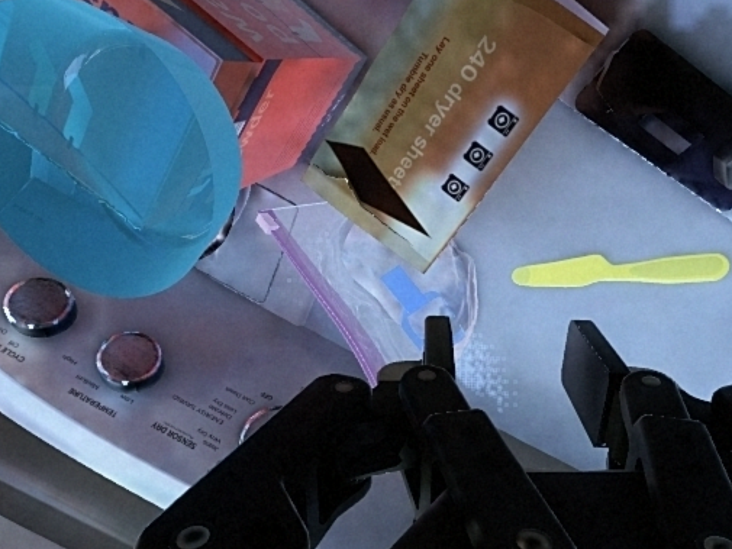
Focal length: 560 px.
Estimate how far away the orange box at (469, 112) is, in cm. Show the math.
Actual size ≈ 9.7 cm
Edge pixels: (382, 47), (518, 149)
Size in pixels = √((518 - 382)² + (149 - 47)²) = 170 px
Depth = focal length × actual size / size in pixels = 560 × 9.7 / 170 = 32.0 cm
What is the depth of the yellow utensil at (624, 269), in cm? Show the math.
Actual size ≈ 17.0 cm
Edge pixels: (513, 273), (728, 266)
Size in pixels = √((728 - 513)² + (273 - 266)²) = 215 px
Depth = focal length × actual size / size in pixels = 560 × 17.0 / 215 = 44.3 cm
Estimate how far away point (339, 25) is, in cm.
43.4
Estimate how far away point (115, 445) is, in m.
0.456
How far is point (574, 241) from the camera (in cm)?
46.9
